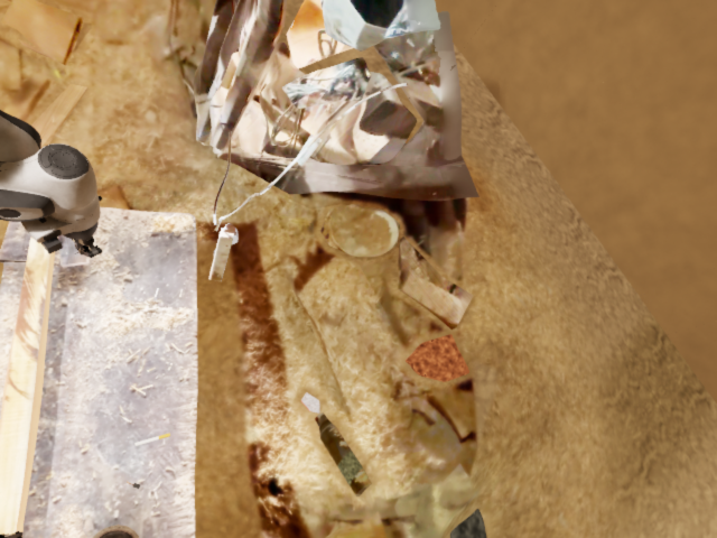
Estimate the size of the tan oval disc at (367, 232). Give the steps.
Physical span: about 24.8 cm
Edge pixels: (323, 223), (397, 239)
Span in pixels = sqrt((397 - 323)^2 + (239 - 223)^2) = 76 px
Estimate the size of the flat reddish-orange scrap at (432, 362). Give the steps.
Physical span: about 15.4 cm
Edge pixels: (413, 370), (460, 352)
Span in pixels = sqrt((460 - 413)^2 + (370 - 352)^2) = 50 px
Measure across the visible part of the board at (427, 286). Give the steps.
Physical span: about 27.0 cm
Edge pixels: (397, 260), (462, 315)
Span in pixels = sqrt((462 - 397)^2 + (315 - 260)^2) = 85 px
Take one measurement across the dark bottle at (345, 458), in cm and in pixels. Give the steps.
Physical span: about 23.3 cm
Edge pixels: (321, 421), (365, 490)
Span in pixels = sqrt((365 - 321)^2 + (490 - 421)^2) = 82 px
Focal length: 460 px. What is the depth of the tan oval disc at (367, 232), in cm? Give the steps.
Distance = focal length * physical span / span in pixels = 460 * 24.8 / 76 = 150.1 cm
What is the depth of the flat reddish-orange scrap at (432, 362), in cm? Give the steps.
Distance = focal length * physical span / span in pixels = 460 * 15.4 / 50 = 141.7 cm
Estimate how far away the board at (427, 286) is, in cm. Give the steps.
Distance = focal length * physical span / span in pixels = 460 * 27.0 / 85 = 146.1 cm
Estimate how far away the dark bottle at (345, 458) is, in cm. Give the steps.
Distance = focal length * physical span / span in pixels = 460 * 23.3 / 82 = 130.7 cm
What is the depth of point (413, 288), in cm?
142.2
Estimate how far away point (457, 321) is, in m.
1.384
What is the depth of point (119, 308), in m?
1.104
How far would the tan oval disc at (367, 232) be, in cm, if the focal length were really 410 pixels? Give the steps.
Distance = focal length * physical span / span in pixels = 410 * 24.8 / 76 = 133.8 cm
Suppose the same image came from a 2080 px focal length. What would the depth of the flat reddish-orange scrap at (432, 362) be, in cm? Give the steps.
Distance = focal length * physical span / span in pixels = 2080 * 15.4 / 50 = 640.6 cm
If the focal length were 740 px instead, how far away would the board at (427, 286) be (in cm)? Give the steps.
Distance = focal length * physical span / span in pixels = 740 * 27.0 / 85 = 235.1 cm
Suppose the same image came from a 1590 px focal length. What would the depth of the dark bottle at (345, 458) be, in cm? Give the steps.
Distance = focal length * physical span / span in pixels = 1590 * 23.3 / 82 = 451.8 cm
